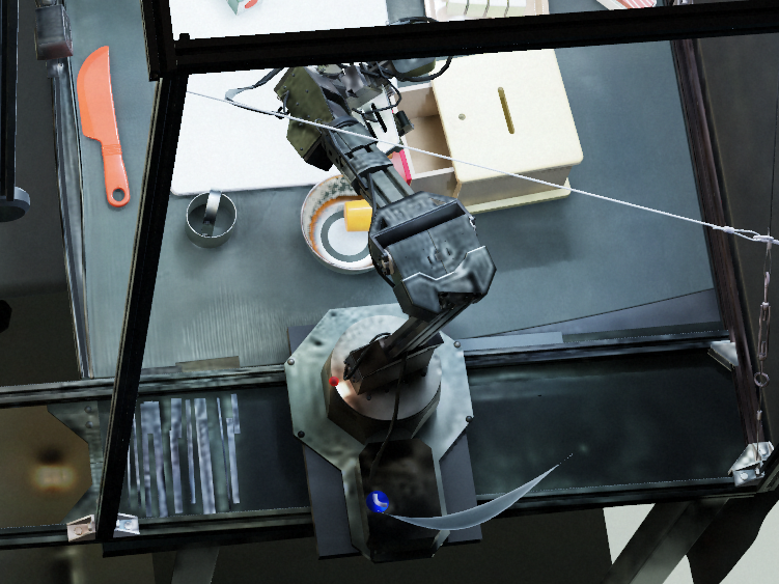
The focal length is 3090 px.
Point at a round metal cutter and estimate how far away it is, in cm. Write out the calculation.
Location: (211, 214)
Edges: (186, 235), (233, 204)
Span in the image = sqrt((233 - 186)^2 + (235 - 204)^2) = 56 px
Real span: about 6.4 cm
Depth = focal length * real span / span in the image = 3090 * 6.4 / 56 = 353.1 cm
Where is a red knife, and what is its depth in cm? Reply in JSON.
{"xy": [87, 88], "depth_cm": 358.9}
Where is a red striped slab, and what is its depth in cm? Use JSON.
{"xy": [638, 0], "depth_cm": 369.9}
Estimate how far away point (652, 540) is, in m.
3.862
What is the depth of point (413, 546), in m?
3.395
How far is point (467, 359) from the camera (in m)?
3.530
